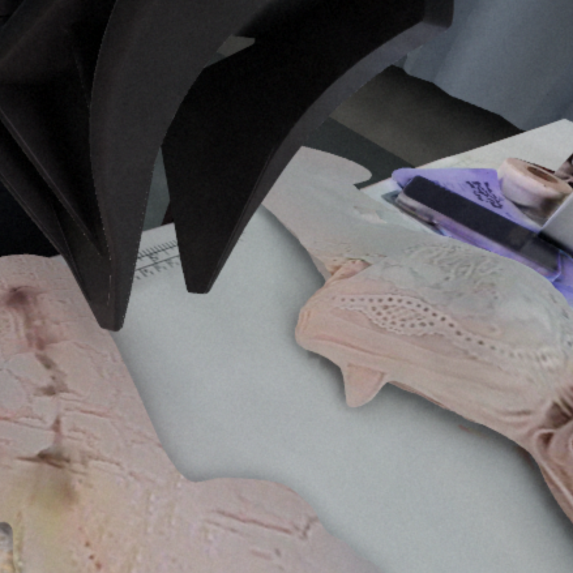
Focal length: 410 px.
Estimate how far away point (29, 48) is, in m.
0.082
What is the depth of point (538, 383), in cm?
21.9
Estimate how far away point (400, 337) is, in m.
0.221
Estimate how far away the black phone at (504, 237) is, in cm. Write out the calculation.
Real span ≈ 16.1 cm
Opposite edges: (404, 186), (559, 265)
Span in the image = √((559 − 404)² + (265 − 186)²) = 174 px
Distance = focal length × real span ÷ span in the image = 410 × 16.1 ÷ 174 = 37.9 cm
